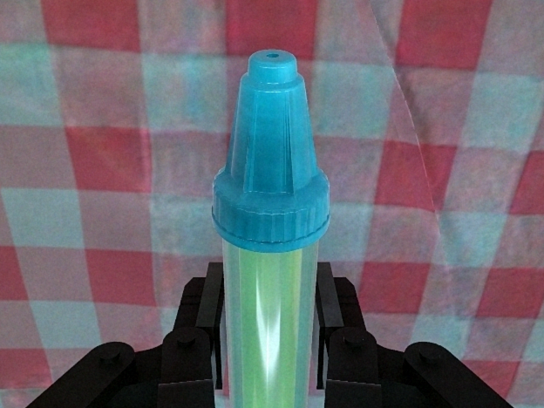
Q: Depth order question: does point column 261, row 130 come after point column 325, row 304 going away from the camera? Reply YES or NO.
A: NO
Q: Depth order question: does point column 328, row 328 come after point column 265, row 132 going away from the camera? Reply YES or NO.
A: YES
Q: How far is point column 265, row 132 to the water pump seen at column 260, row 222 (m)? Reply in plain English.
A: That's roughly 0.021 m.
